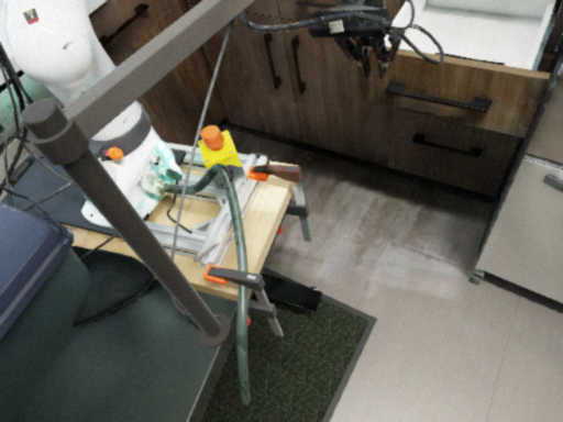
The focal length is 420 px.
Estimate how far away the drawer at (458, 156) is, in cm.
136.8
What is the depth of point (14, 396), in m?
0.68
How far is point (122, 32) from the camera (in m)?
1.35
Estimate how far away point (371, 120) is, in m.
1.50
